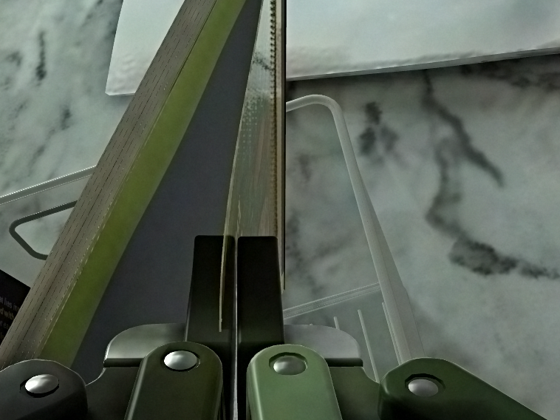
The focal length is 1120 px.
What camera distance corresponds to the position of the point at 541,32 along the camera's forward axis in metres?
0.46

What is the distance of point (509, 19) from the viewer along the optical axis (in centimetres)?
46.7

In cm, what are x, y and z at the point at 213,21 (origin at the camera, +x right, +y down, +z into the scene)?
(-1.2, -3.5, 20.7)

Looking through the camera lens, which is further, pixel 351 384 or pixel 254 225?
pixel 254 225

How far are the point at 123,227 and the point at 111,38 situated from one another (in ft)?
1.20

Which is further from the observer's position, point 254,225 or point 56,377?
point 254,225

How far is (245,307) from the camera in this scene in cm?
17.8

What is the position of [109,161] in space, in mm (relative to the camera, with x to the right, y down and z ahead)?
(-29, -8, 187)

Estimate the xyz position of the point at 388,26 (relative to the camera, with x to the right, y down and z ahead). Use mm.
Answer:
(47, -79, 483)

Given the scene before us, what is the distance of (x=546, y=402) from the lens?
40.1cm

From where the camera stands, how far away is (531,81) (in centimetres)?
46.6

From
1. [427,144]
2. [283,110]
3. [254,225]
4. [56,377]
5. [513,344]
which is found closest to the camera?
[56,377]

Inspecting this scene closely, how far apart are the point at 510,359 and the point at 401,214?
2.93 inches

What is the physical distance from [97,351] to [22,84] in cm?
36.6

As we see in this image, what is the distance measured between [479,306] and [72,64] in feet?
0.77

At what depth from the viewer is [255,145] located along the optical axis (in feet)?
0.74

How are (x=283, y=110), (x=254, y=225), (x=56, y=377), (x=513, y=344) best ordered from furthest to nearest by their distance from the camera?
1. (x=513, y=344)
2. (x=283, y=110)
3. (x=254, y=225)
4. (x=56, y=377)

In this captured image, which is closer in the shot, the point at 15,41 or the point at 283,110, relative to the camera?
the point at 283,110

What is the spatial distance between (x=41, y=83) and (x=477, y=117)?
212mm

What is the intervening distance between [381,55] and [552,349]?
5.72 inches

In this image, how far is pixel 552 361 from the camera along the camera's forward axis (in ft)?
1.34

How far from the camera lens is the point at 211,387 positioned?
155 millimetres

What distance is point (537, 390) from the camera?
1.325 ft
